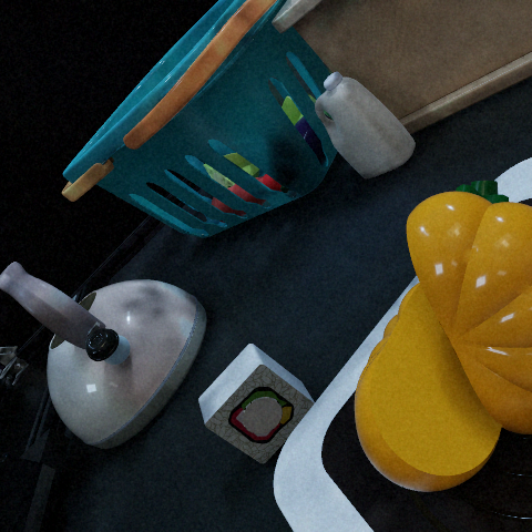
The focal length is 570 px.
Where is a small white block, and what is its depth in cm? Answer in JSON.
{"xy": [266, 419], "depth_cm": 25.1}
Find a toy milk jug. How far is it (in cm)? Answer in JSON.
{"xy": [365, 115], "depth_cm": 33.3}
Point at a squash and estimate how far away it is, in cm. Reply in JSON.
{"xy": [499, 297], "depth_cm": 11.5}
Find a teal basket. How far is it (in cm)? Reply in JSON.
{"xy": [237, 40], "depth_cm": 32.8}
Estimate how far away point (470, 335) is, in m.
0.12
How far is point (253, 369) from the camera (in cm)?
24.3
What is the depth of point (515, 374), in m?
0.12
